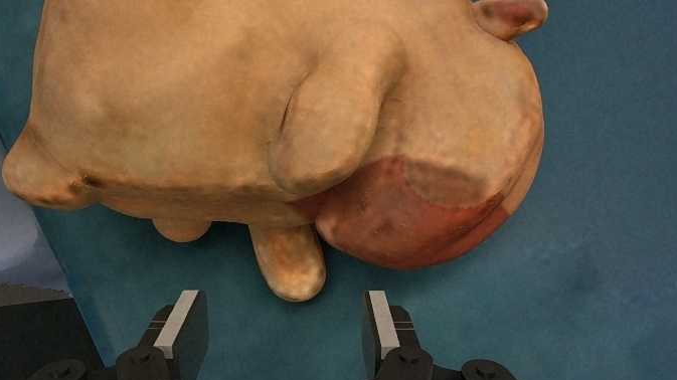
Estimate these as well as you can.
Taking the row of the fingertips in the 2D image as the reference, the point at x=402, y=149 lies above it.
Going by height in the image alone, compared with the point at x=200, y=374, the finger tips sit higher.
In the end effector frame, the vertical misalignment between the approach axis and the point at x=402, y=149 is 52 mm up.
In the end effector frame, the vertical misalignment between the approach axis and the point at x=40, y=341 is 176 mm down.
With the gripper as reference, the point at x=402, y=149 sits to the right.
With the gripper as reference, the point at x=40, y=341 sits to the left.
